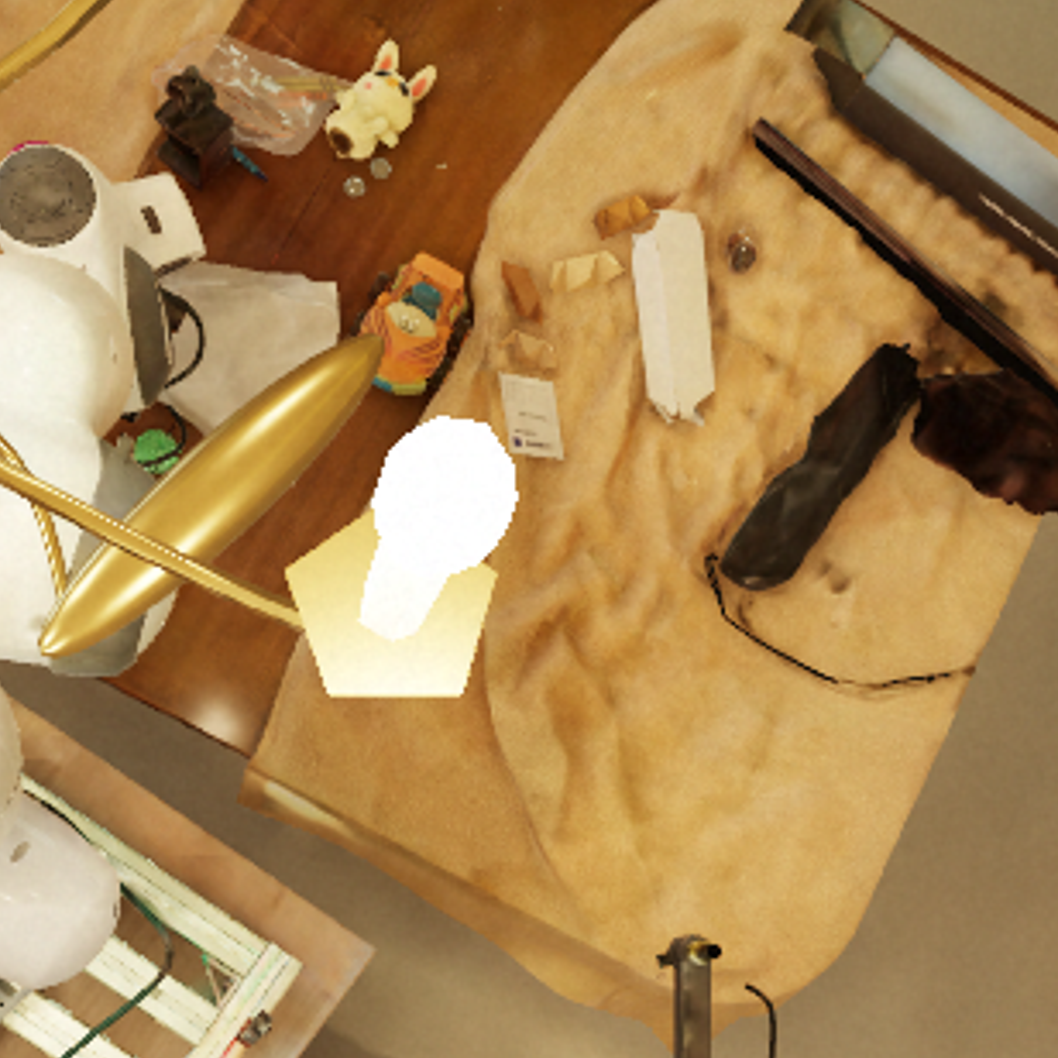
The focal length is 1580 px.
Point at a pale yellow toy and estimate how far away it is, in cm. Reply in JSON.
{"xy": [365, 111], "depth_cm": 147.6}
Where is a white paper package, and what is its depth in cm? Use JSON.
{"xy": [685, 324], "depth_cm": 148.8}
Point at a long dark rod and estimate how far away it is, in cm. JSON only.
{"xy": [1021, 352], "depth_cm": 160.0}
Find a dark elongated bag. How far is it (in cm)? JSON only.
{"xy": [853, 420], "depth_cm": 150.5}
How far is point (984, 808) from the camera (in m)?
2.359
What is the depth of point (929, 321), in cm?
160.6
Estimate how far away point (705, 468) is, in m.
1.533
